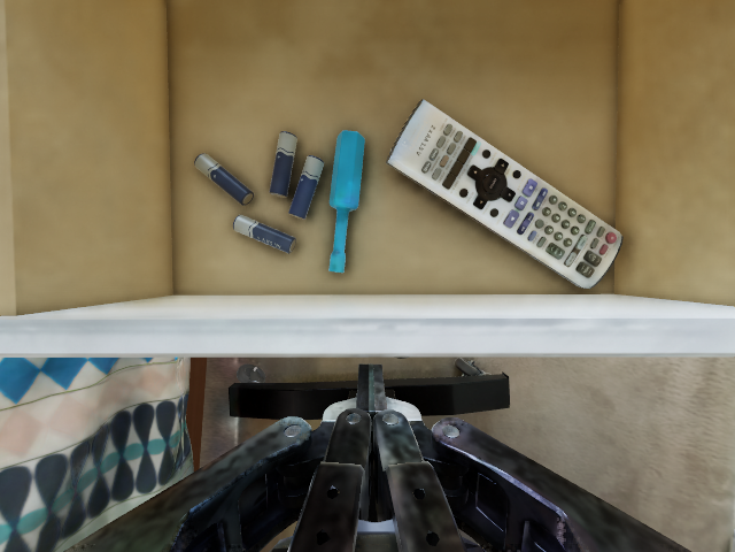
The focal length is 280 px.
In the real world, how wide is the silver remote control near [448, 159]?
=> approximately 51 mm
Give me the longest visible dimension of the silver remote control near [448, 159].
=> approximately 190 mm
